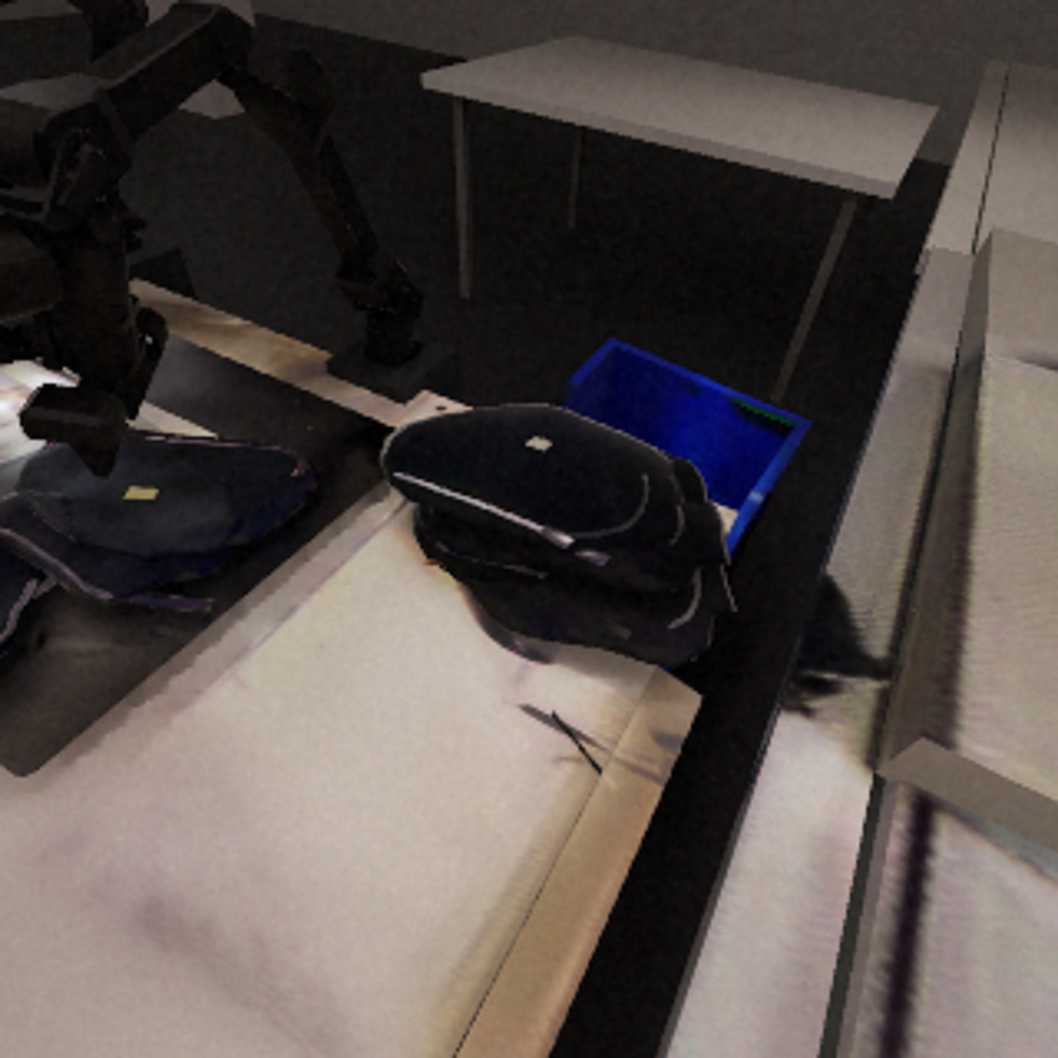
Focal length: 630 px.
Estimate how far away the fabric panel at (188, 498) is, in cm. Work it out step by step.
True span ≈ 29.8 cm
Opposite edges: (17, 481), (297, 510)
Span in pixels = √((297 - 17)² + (510 - 481)²) = 281 px
Distance from the camera = focal length × true span / span in pixels = 630 × 29.8 / 281 = 66.8 cm
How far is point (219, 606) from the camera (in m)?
0.616
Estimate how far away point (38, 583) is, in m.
0.600
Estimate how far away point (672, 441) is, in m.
1.442
